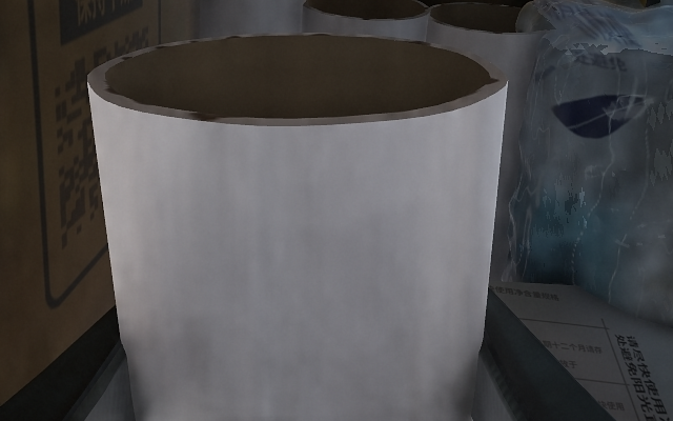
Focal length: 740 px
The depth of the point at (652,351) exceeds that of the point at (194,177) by 151 millimeters.
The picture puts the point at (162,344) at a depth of 71 millimeters.
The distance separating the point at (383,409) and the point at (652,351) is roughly 168 millimeters.
